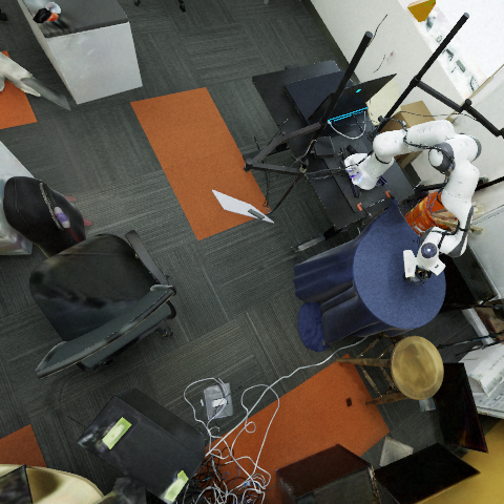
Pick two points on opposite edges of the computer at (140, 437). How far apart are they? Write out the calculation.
Actual size ≈ 50.9 cm
Edge pixels: (100, 411), (194, 474)
Size in the image = √((194 - 100)² + (474 - 411)²) = 113 px
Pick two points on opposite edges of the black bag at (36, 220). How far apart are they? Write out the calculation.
Actual size ≈ 30.8 cm
Edge pixels: (23, 237), (60, 193)
Size in the image = √((60 - 23)² + (237 - 193)²) = 57 px
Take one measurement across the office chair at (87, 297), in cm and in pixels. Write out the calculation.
Actual size ≈ 58.6 cm
Edge pixels: (64, 249), (116, 356)
Size in the image = √((116 - 64)² + (356 - 249)²) = 119 px
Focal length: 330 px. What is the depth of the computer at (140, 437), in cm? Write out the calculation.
Distance = focal length · actual size / size in the image = 330 · 50.9 / 113 = 148.6 cm
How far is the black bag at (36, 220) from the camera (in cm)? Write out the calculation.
Distance = focal length · actual size / size in the image = 330 · 30.8 / 57 = 178.3 cm
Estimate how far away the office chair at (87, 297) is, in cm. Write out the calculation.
Distance = focal length · actual size / size in the image = 330 · 58.6 / 119 = 162.5 cm
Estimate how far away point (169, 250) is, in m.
2.25
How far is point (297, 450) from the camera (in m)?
2.11
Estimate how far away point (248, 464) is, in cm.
200.3
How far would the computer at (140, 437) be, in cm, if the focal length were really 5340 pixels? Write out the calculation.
Distance = focal length · actual size / size in the image = 5340 · 50.9 / 113 = 2405.4 cm
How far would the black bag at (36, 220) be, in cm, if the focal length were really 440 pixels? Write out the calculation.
Distance = focal length · actual size / size in the image = 440 · 30.8 / 57 = 237.8 cm
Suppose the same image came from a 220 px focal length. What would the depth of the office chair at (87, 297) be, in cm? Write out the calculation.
Distance = focal length · actual size / size in the image = 220 · 58.6 / 119 = 108.3 cm
